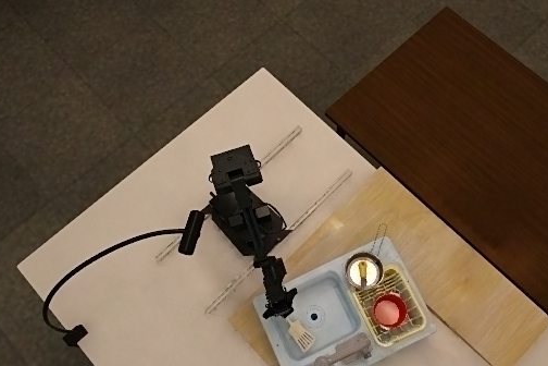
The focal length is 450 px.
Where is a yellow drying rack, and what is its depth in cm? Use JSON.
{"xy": [388, 273], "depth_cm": 119.9}
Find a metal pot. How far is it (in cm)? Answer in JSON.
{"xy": [376, 269], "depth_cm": 115.7}
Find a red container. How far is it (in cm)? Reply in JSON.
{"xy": [386, 307], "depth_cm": 118.5}
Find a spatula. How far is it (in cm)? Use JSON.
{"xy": [300, 331], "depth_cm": 116.6}
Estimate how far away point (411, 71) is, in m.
1.48
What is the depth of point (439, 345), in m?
1.20
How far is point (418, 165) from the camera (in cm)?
137.7
